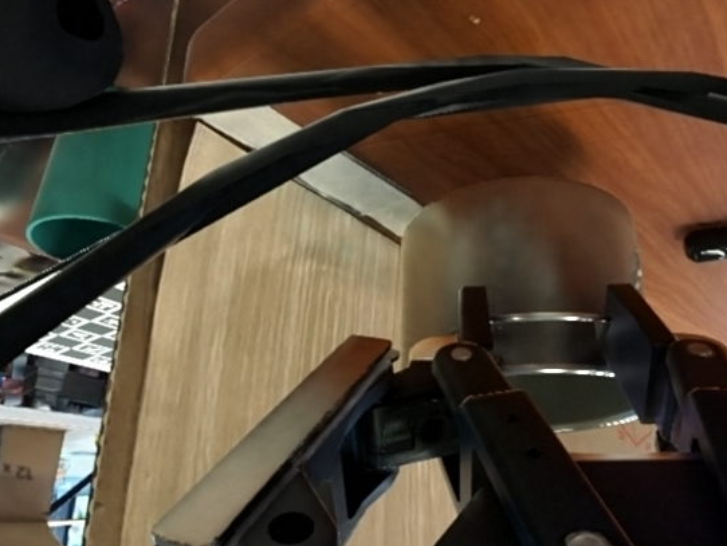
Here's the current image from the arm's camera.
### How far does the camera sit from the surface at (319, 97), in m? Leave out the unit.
0.076

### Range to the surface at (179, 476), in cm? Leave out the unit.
18.3

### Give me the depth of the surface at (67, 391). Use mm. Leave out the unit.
1719

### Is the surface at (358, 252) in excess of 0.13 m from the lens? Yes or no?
yes

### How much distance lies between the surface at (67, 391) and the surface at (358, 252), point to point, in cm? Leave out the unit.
168.0

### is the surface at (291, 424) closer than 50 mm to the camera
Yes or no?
no

